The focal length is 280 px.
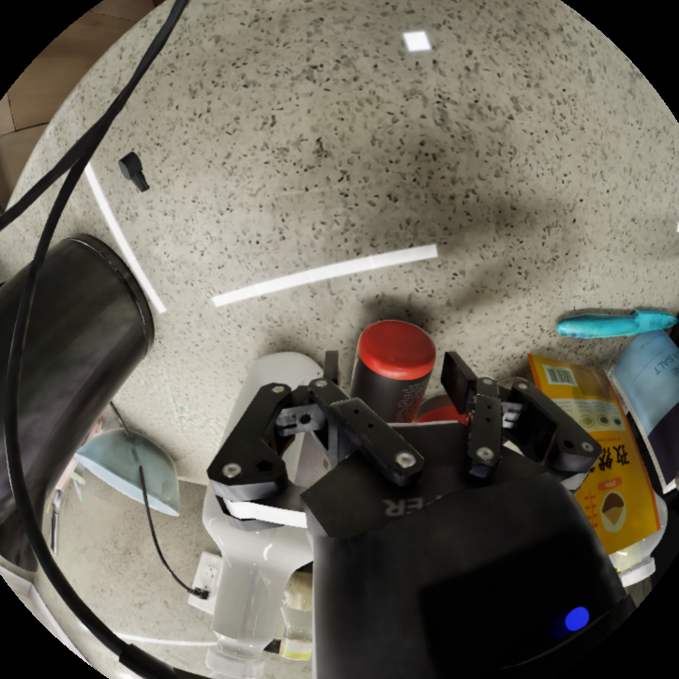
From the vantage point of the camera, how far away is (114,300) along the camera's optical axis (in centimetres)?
16.4

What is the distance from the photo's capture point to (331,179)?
0.13 m

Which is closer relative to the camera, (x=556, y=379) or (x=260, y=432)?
(x=260, y=432)

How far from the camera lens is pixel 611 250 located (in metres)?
0.13

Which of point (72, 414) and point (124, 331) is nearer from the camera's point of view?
point (72, 414)

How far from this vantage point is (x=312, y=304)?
18.7 centimetres

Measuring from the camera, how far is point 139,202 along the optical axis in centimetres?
14.4

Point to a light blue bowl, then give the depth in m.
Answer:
[125,459], 0.316 m

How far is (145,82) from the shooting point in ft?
0.29

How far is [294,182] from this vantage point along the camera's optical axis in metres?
0.14

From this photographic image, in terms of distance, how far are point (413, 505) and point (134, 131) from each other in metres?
0.24

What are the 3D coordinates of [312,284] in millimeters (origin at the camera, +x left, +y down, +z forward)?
(17, -35, 177)

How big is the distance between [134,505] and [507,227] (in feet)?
2.77

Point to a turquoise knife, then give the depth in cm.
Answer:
[604,323], 14.9 cm

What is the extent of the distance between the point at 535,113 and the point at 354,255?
140 millimetres

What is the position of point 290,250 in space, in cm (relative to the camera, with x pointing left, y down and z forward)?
(3.0, -5.4, 16.3)

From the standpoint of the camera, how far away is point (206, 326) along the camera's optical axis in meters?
0.21

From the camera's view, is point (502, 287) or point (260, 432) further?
point (502, 287)

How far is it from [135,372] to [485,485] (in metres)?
0.35
